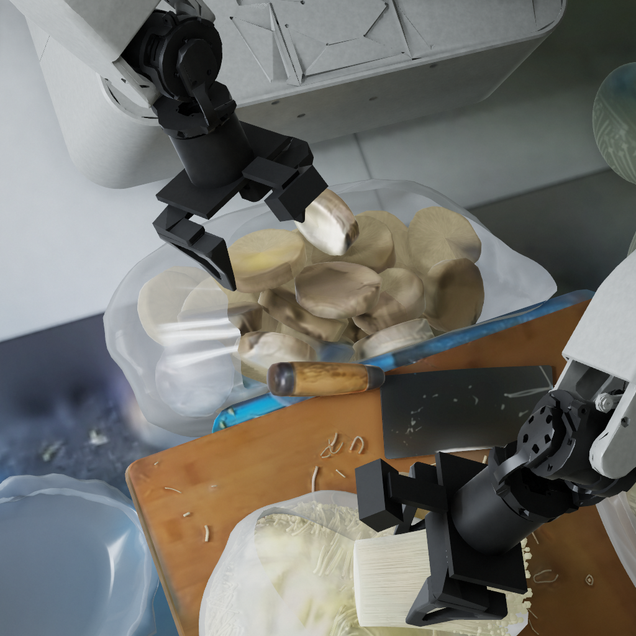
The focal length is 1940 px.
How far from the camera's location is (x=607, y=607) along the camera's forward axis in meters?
1.80

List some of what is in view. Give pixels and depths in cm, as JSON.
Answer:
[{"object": "dark cleaver", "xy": [495, 404], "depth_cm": 181.5}, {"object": "thick round slice", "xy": [259, 251], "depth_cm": 193.8}]

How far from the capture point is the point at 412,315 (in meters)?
1.91

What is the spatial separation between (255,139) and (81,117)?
13.10 inches

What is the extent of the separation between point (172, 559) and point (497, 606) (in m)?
0.38

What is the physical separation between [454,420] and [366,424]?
0.09 metres

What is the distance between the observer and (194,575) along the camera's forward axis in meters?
1.70

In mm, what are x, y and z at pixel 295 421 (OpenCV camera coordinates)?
(-21, 94, 1759)

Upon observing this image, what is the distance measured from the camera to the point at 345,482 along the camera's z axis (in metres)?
1.76

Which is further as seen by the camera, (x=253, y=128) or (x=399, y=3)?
(x=399, y=3)

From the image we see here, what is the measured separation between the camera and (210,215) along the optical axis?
157.1 centimetres

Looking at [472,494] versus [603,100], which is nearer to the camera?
[472,494]

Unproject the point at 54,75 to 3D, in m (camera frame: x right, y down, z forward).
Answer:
(-0.265, -0.244, 1.951)

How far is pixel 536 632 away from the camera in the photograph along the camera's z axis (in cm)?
177.0

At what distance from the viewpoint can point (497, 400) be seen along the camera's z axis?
181.7cm

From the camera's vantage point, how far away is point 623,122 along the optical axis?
2.14 meters

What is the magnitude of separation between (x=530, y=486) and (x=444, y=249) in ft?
2.10

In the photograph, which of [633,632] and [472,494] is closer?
[472,494]
